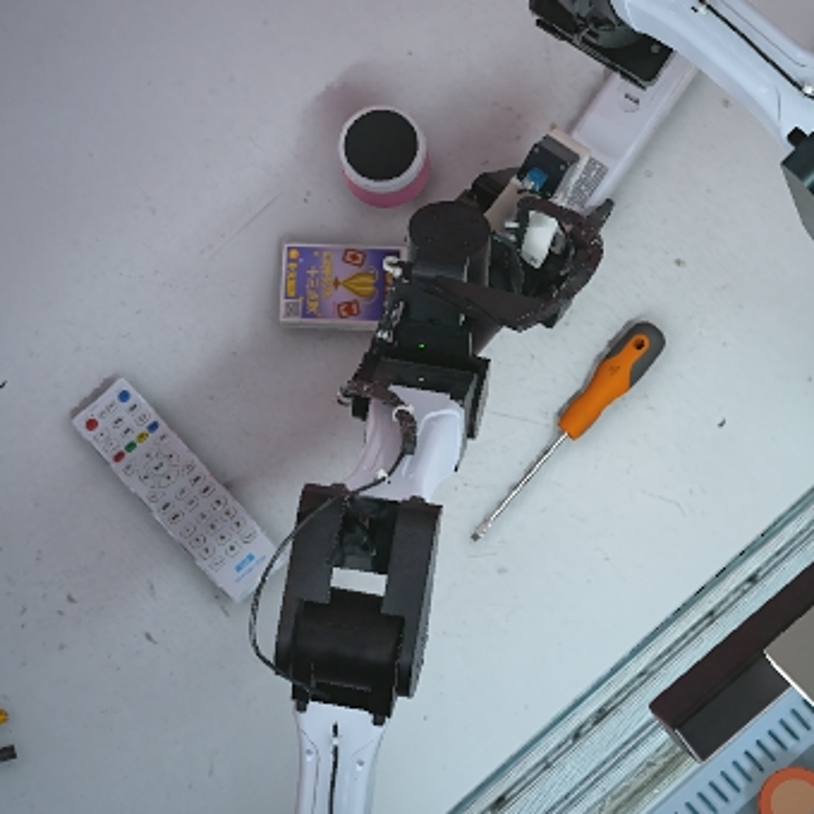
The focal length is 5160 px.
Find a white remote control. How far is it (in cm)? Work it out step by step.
Pixel: (120, 432)
Edges: (153, 513), (205, 466)
Span in pixels = sqrt((205 - 153)^2 + (513 - 466)^2) = 70 px
Physical span ≈ 4.9 cm
Depth = focal length * physical span / span in pixels = 5160 * 4.9 / 70 = 361.2 cm
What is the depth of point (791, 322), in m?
3.67
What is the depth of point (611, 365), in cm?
364.2
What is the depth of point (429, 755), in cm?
361.1
